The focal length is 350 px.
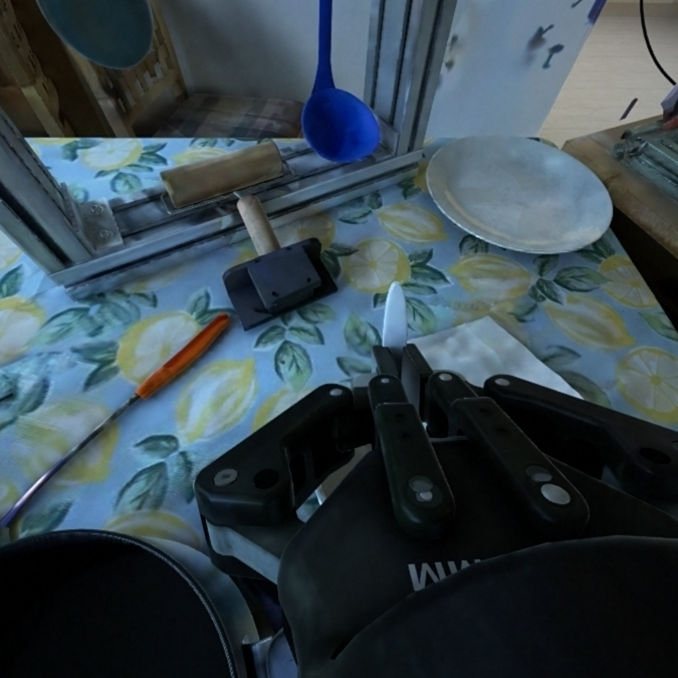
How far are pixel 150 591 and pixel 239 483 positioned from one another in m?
0.225

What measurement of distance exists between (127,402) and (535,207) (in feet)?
1.618

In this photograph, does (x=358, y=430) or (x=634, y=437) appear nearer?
(x=634, y=437)

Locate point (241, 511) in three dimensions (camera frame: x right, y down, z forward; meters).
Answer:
(-0.022, 0.039, 0.079)

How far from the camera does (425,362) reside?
145mm

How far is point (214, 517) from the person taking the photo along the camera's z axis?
81 millimetres

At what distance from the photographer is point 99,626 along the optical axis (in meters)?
0.222

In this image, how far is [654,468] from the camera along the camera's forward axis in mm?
80

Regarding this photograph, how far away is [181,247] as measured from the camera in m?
0.374

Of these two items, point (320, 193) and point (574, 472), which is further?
point (320, 193)

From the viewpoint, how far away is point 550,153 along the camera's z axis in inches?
18.21

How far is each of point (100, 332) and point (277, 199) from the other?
0.220 m

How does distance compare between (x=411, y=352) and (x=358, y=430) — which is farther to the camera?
(x=411, y=352)

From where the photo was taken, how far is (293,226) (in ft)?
1.357

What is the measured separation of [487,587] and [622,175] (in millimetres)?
691

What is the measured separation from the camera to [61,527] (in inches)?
9.94

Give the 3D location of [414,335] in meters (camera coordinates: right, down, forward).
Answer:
(0.074, -0.003, 0.342)
